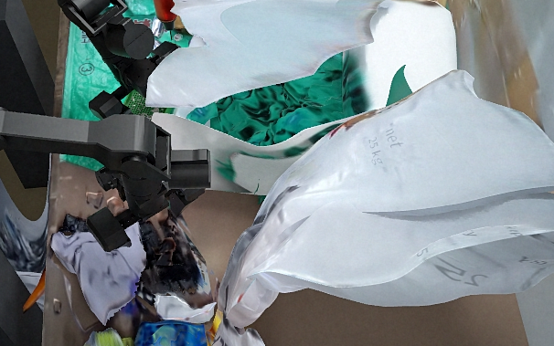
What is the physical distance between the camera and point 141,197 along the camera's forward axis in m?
1.21

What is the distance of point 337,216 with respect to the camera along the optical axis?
1.14m

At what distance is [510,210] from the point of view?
103.7 centimetres

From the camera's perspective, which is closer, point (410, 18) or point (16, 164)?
point (410, 18)

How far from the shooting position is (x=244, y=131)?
1497 mm

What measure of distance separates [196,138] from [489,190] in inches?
19.75

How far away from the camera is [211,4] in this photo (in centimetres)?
141.7

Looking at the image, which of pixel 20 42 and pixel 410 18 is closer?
pixel 410 18

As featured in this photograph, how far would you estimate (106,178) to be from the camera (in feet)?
4.13

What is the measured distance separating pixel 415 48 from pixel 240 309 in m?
0.55

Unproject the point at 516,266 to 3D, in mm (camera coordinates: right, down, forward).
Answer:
(280, 109, 965)

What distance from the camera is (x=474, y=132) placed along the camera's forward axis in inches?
44.07

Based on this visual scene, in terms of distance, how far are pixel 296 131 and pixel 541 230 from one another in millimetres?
527

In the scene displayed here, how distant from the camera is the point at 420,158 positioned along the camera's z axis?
113.7cm

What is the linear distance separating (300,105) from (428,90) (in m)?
0.32

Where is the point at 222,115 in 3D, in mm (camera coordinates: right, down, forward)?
(-101, -107, 1537)

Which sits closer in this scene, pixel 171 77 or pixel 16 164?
pixel 171 77
